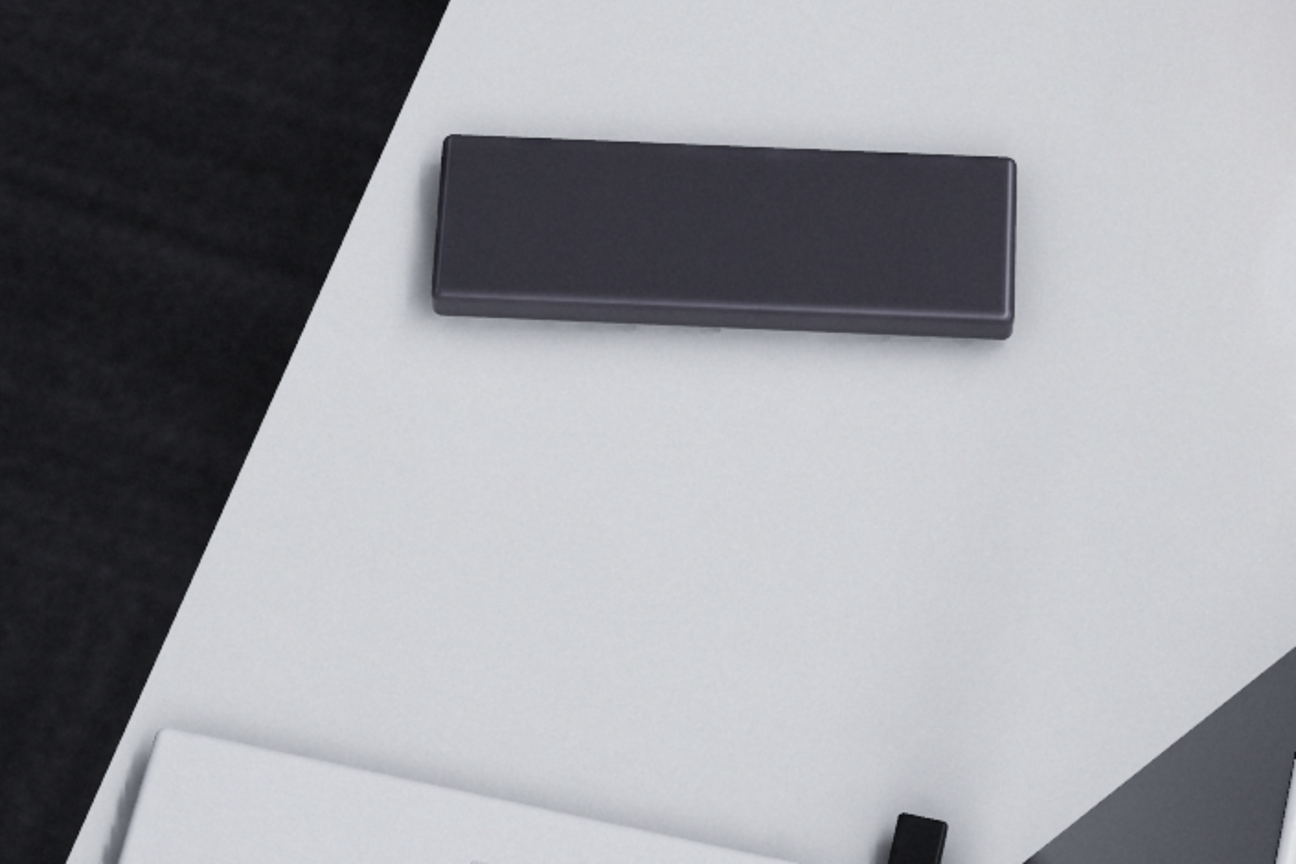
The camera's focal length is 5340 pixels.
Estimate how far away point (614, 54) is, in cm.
148.2
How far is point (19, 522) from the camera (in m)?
2.261
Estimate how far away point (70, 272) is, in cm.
231.9
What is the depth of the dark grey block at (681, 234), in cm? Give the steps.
True size ≈ 15.6 cm
Opposite edges: (435, 223), (1016, 249)
Apparent size = sqrt((1016 - 435)^2 + (249 - 223)^2) = 582 px
Depth = focal length * true size / apparent size = 5340 * 15.6 / 582 = 143.1 cm
